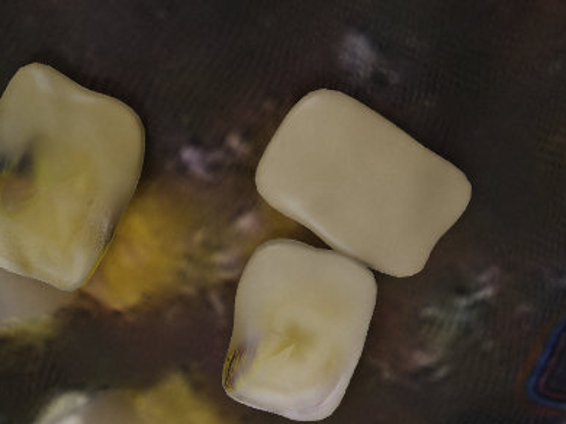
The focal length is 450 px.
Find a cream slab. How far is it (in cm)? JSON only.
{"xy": [305, 173], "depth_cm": 15.7}
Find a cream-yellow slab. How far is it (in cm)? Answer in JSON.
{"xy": [285, 311], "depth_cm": 17.1}
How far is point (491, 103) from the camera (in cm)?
16.1
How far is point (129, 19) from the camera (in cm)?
15.4
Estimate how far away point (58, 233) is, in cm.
16.2
